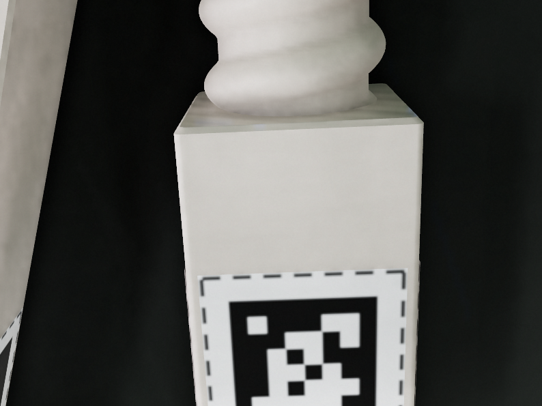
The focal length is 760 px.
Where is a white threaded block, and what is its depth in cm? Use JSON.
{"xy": [289, 78], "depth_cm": 9.2}
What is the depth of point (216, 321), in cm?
10.0
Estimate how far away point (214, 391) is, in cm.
10.4
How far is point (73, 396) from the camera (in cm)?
14.1
